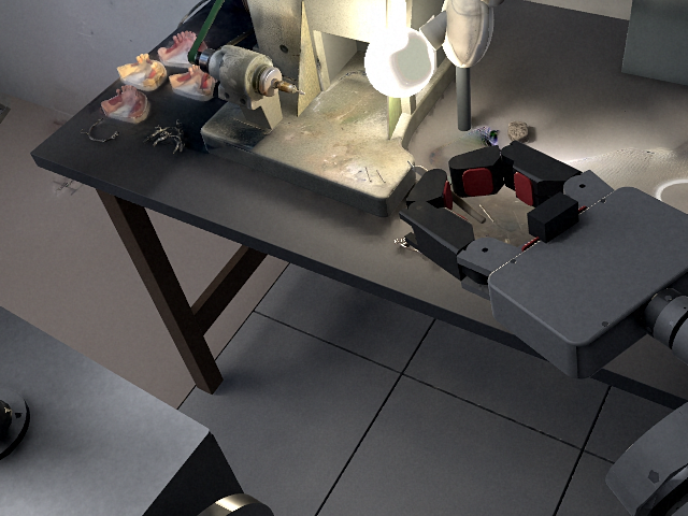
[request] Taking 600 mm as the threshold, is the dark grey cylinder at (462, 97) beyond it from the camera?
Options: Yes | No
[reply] Yes
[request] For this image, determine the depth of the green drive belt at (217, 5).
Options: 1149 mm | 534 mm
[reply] 1149 mm
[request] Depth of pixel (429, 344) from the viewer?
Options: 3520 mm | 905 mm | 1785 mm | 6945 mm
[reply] 1785 mm
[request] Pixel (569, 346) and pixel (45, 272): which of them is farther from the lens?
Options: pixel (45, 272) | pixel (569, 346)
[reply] pixel (45, 272)
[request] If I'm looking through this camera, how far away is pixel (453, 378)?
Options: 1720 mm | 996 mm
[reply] 1720 mm
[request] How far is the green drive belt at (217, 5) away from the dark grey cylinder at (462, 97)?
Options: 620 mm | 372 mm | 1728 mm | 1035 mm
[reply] 372 mm
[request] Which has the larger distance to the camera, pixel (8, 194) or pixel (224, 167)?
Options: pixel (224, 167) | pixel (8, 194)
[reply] pixel (8, 194)
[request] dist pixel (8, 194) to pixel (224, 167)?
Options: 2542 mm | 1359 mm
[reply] 1359 mm
